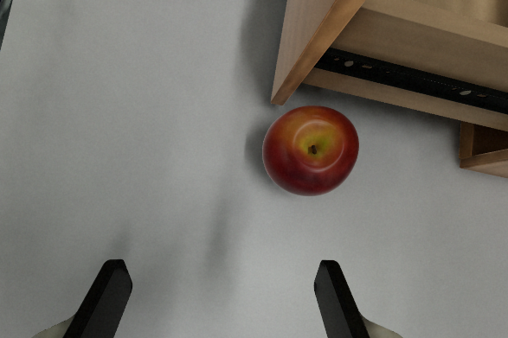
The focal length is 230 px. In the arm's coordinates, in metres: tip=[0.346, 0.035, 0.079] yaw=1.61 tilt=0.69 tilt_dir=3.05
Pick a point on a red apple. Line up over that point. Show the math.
Red apple: pixel (294, 161)
Spot straight below the gripper: (216, 227)
Error right in the image ≈ 0.058 m
Error up in the image ≈ 0.058 m
Image right, in the arm's axes = (cos(yaw), sin(yaw)) = (cos(1.61), sin(1.61)) = (-0.039, 0.999)
Image up, in the arm's axes = (-sin(yaw), cos(yaw)) = (-0.999, -0.039)
Move = error right * image right + error up * image up = 0.058 * (-0.039, 0.999) + 0.058 * (-0.999, -0.039) = (-0.060, 0.056) m
Target = tip + move = (0.346, 0.035) + (-0.060, 0.056) = (0.286, 0.091) m
Length of the move = sqrt((-0.060)^2 + 0.056^2) = 0.082 m
Lined up to begin with (within 0.02 m)? 0.082 >= 0.02, so no
